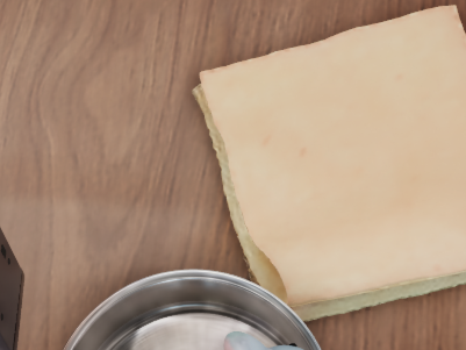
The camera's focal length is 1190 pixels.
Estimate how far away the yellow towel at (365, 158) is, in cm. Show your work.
Physical span ≈ 10.6 cm
Edge pixels: (331, 36), (405, 297)
Span in the image = √((405 − 331)² + (297 − 36)²) = 271 px
Distance from the camera = focal length × physical span ÷ span in the image = 1190 × 10.6 ÷ 271 = 46.5 cm
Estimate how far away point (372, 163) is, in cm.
44.3
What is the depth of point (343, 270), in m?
0.424
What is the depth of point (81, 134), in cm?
46.9
